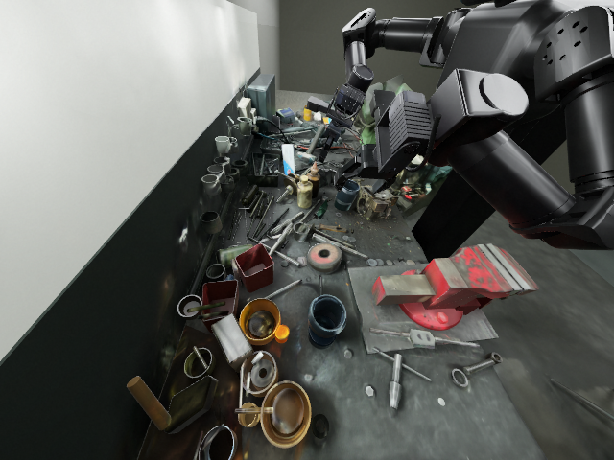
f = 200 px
[INFO] true distance the cream plastic bottle near column 303, row 194 to the olive green cup near column 188, row 369: 0.551 m
[INFO] depth of the cream plastic bottle near column 303, row 194: 0.703 m
[INFO] the grey tin near column 238, row 352 distance from the spot at column 576, row 227: 0.523 m
[INFO] depth of the spot at column 377, row 202: 0.681 m
